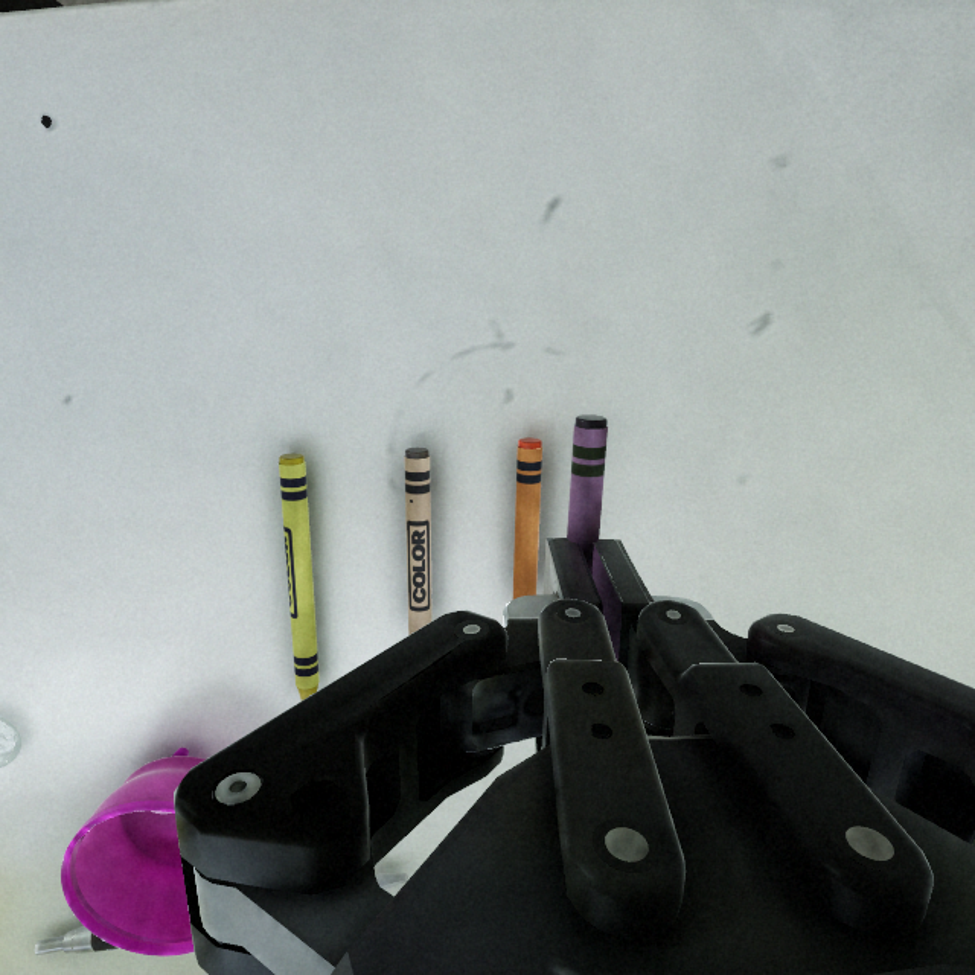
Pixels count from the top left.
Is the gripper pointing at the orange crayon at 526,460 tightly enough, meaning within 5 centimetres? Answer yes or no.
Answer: Yes.
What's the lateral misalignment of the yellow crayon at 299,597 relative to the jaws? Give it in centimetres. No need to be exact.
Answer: Estimate: 8 centimetres to the left.
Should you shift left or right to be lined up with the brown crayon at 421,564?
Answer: Left.
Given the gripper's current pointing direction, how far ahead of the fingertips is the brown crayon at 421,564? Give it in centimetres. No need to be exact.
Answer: 4 centimetres.
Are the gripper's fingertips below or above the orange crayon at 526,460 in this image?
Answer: The gripper's fingertips appear below the orange crayon at 526,460 in the image.
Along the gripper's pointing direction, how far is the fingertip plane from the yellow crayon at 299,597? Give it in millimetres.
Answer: Approximately 43 millimetres.
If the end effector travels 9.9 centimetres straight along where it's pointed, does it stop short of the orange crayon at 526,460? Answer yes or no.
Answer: No.
